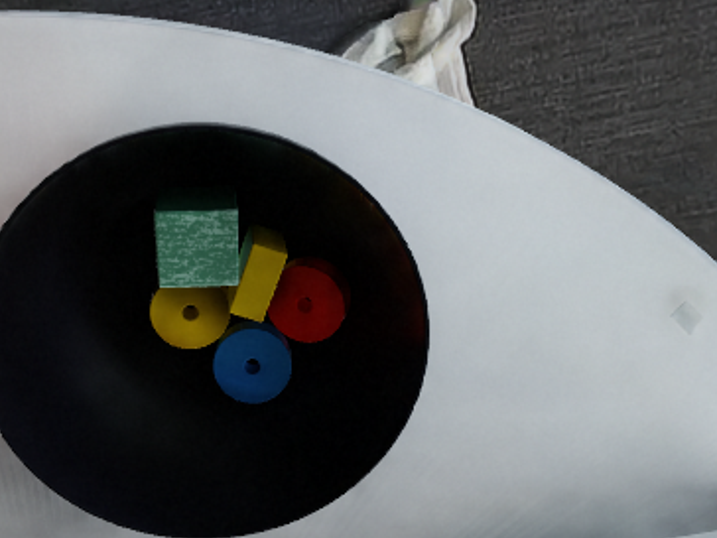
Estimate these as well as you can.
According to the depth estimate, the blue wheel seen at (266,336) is 35.1 centimeters from the camera.
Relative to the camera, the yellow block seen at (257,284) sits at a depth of 32.7 centimeters.
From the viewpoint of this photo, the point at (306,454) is 35.2 centimeters away.
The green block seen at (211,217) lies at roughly 30.8 centimeters from the camera.
